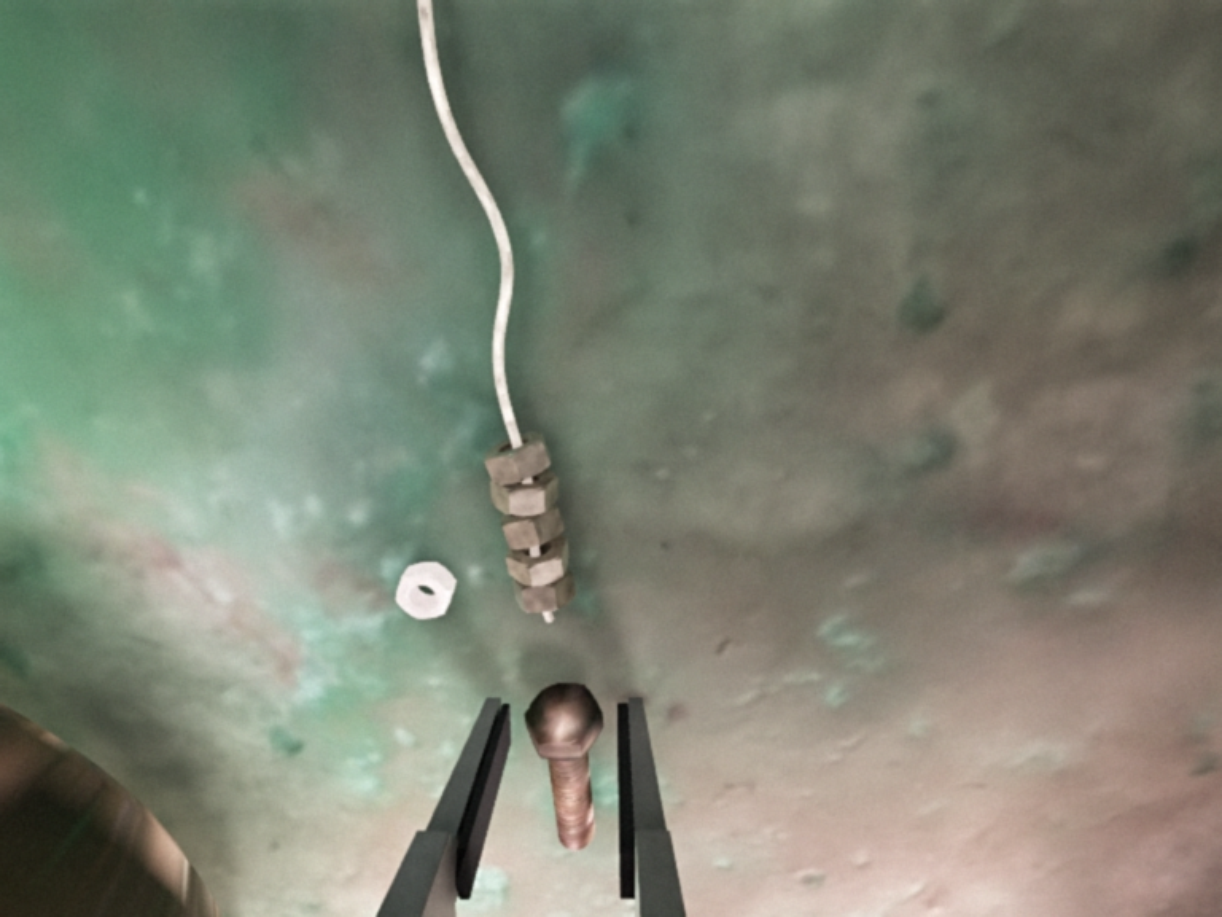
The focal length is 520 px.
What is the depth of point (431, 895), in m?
0.090
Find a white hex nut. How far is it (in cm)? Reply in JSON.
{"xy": [416, 605], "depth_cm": 13.4}
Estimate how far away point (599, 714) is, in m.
0.141
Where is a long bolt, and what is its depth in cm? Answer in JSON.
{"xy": [579, 720], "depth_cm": 13.9}
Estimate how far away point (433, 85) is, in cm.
9.3
